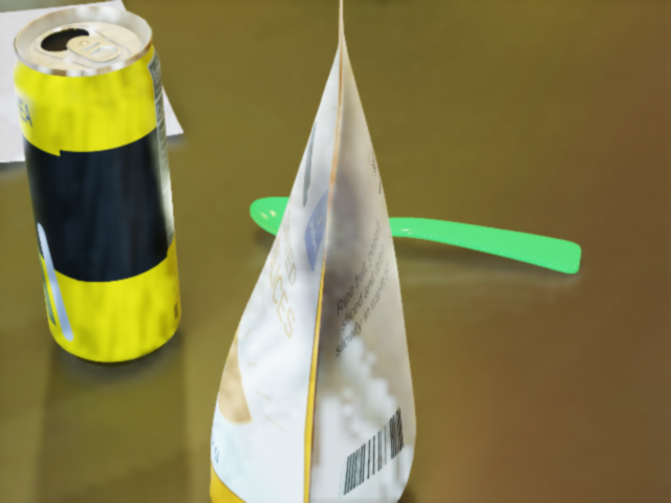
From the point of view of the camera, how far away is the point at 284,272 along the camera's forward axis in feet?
1.684

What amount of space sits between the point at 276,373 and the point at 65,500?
13.3 cm

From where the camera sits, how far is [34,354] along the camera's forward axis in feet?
2.234

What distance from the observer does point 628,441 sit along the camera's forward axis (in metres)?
0.633

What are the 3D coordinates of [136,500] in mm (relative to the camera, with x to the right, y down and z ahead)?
(-76, 96, 609)

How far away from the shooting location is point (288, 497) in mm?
552

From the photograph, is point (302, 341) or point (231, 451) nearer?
point (302, 341)

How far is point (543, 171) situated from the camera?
794mm

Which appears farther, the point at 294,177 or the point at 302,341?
the point at 294,177

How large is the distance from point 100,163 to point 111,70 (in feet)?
0.127

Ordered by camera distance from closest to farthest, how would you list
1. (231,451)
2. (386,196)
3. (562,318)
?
(231,451) → (562,318) → (386,196)

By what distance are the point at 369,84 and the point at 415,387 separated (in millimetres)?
254

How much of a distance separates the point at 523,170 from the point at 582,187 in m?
0.032

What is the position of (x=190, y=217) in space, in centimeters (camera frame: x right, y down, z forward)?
(-7.0, -1.6, 76.4)

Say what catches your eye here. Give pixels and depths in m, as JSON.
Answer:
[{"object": "pouch", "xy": [294, 400], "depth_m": 0.516}, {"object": "green spoon", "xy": [512, 242], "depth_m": 0.732}, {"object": "yellow drink can", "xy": [70, 59], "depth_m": 0.602}]

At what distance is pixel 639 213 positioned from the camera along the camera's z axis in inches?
30.06

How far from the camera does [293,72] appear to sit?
0.878 metres

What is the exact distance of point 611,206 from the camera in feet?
2.520
